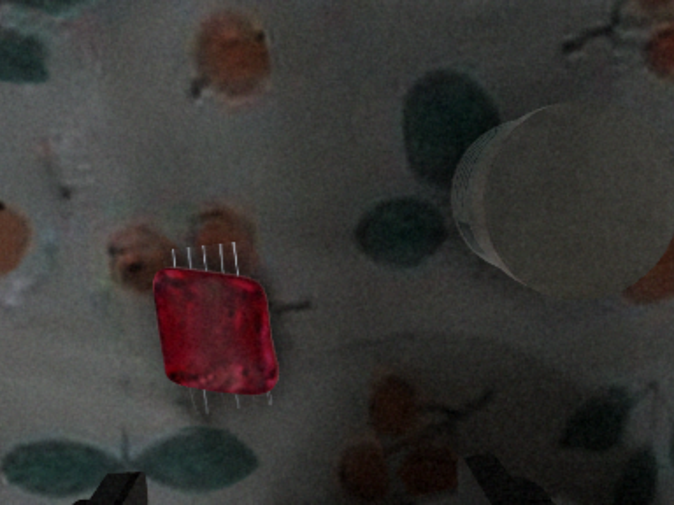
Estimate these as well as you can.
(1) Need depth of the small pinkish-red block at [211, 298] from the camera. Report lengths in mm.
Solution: 219 mm.
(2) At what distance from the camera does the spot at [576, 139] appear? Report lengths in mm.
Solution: 180 mm.
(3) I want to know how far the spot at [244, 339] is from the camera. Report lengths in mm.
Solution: 221 mm.
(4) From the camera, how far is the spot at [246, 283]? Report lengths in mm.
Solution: 220 mm.
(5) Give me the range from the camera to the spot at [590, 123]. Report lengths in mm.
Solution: 179 mm.
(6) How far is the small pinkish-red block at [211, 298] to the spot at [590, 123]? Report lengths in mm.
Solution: 119 mm.
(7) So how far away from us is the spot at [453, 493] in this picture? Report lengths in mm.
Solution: 193 mm.
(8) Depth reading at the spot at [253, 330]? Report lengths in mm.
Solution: 221 mm.
